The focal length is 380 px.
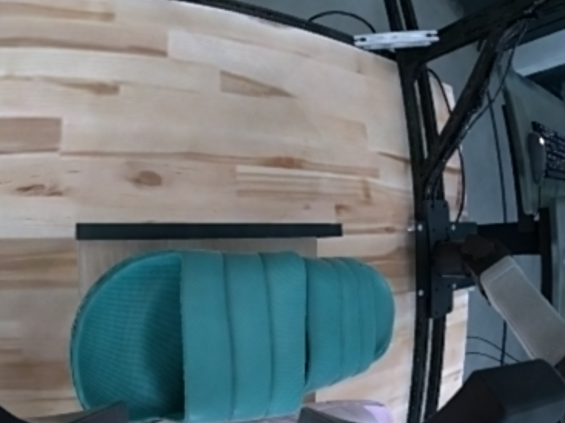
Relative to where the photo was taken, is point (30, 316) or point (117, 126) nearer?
point (30, 316)

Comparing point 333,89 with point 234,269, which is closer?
point 234,269

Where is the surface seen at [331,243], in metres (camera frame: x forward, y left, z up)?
(0.526, -0.069, -0.045)

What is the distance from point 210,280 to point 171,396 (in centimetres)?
7.9

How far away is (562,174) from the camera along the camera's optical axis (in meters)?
0.879

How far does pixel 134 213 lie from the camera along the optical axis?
0.388 metres

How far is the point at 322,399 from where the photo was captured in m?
0.499

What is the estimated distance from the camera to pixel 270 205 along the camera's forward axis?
479mm

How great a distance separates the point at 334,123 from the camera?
0.551 metres

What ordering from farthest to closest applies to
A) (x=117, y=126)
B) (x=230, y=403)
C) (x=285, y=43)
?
1. (x=285, y=43)
2. (x=117, y=126)
3. (x=230, y=403)

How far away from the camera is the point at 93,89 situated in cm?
37.3

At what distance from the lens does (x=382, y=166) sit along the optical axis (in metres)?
0.596

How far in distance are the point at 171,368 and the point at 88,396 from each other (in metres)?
0.058

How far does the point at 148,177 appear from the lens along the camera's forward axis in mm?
400

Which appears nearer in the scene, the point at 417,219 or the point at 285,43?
the point at 285,43

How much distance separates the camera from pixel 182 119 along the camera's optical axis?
427 millimetres

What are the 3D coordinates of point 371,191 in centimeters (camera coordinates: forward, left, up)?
(57.7, -13.9, 3.1)

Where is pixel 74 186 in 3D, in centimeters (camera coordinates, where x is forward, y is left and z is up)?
(35.5, 21.7, 2.8)

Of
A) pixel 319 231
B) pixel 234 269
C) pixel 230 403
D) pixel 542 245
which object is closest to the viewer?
pixel 230 403

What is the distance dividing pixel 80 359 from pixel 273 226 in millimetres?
156

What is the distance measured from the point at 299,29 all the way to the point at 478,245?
41.8 cm

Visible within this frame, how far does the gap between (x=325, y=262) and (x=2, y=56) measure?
1.326ft

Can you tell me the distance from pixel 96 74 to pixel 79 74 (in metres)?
0.020
